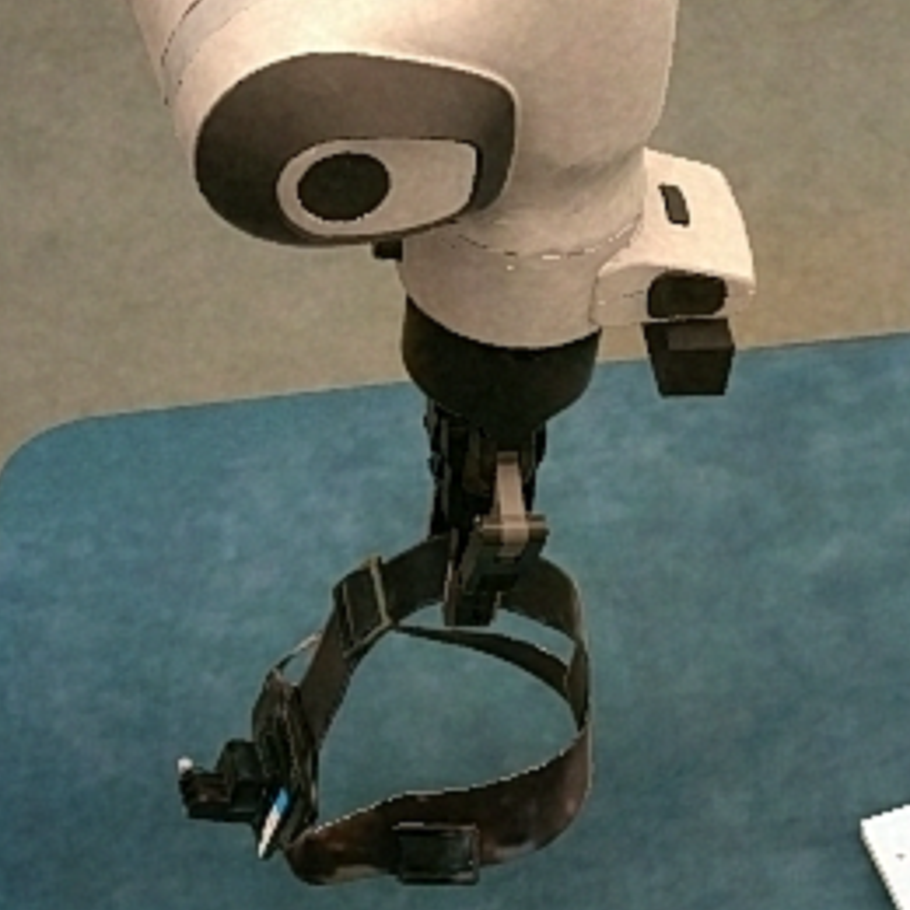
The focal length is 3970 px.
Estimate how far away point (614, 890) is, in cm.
175.8
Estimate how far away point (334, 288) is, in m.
3.166
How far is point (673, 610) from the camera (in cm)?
186.4
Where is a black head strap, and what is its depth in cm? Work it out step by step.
Pixel: (498, 817)
Edges: (252, 708), (590, 708)
Size in the image = 590 - 252 = 338 px
Real size ≈ 14.9 cm
Depth = focal length · real size / size in the image = 3970 · 14.9 / 338 = 175.0 cm
